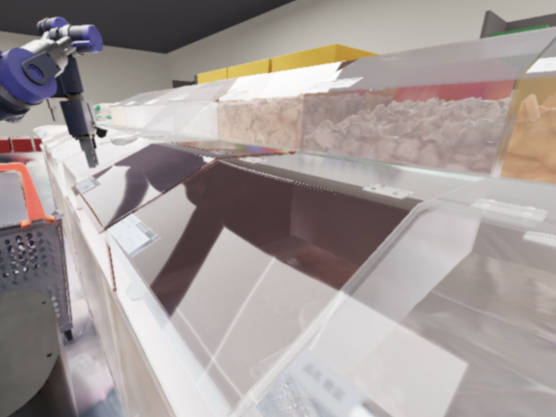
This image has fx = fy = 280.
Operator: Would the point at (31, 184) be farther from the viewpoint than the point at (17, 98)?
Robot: Yes.
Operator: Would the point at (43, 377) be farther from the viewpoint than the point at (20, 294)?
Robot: No.
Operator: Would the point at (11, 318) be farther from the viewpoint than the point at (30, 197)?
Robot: No.
